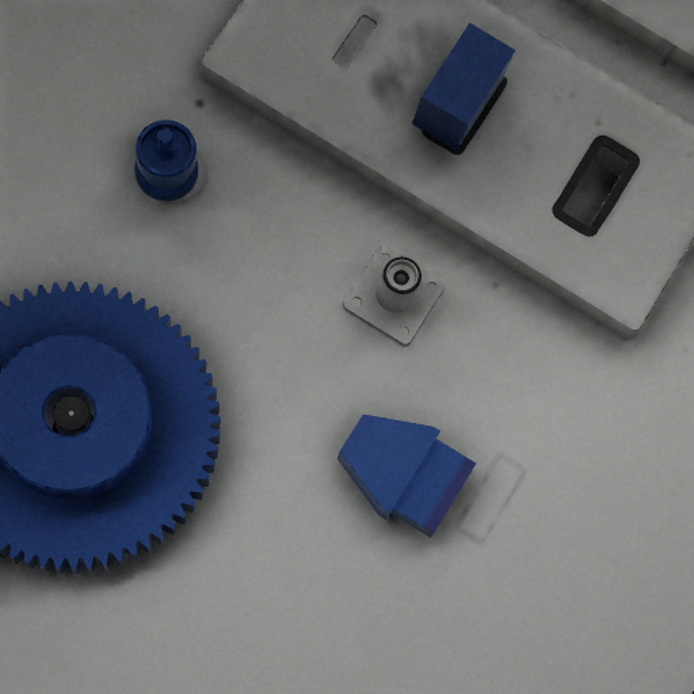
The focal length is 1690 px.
> What's the z-distance of the blue stepped knob at (157, 160) from the camera? I need it in cm. No need to be exact. Don't use digits.
thirty-seven centimetres
> Depth estimate for the blue block at (423, 488), please. I need it in cm. No need to be exact. Don't use digits.
thirty-six centimetres
> What is the distance between the camera and the blue round gear at (57, 349)? I need it in cm. No need to be exact. Don't use digits.
thirty-five centimetres
> how far apart the blue round gear at (57, 349) and the blue stepped knob at (157, 160)
I need it in cm. No need to be exact. Don't use digits.
five centimetres
> Would you say the surface at (611, 435) sits under 60 centimetres away from the camera?
yes
> Estimate depth: the surface at (0, 511). I need it in cm. No need to be exact. Don't use digits.
thirty-five centimetres
> I want to know how far the surface at (328, 96) is from the blue block at (423, 488). I need it in cm. No need to be exact. Don't use digits.
nine centimetres
